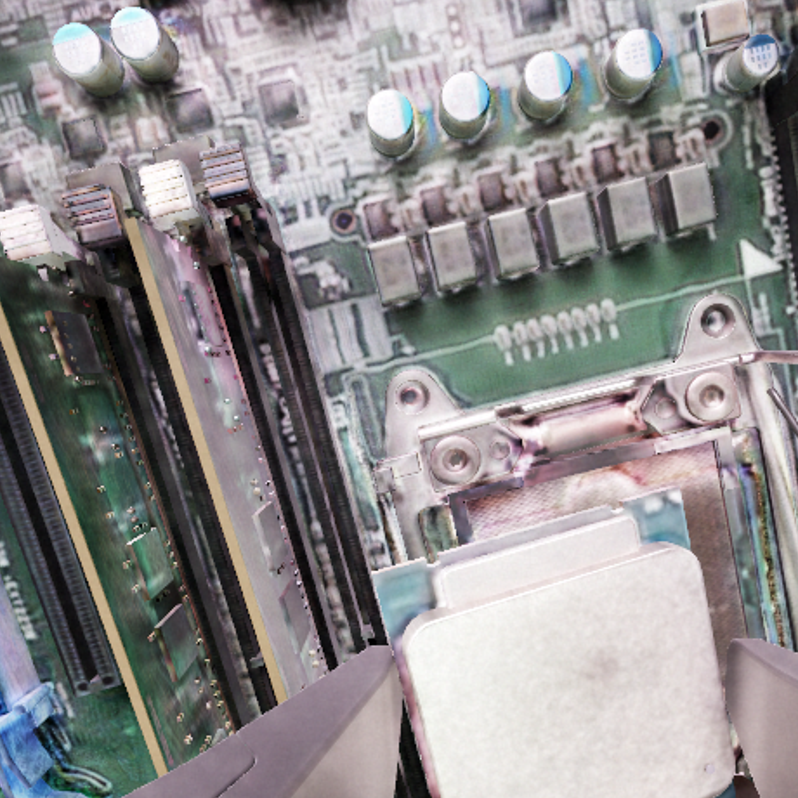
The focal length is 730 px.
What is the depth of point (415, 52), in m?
0.123
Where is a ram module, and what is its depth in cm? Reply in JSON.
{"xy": [236, 443], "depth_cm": 11.4}
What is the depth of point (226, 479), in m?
0.104
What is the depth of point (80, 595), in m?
0.126
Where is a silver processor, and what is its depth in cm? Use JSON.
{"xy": [590, 663], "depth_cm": 9.8}
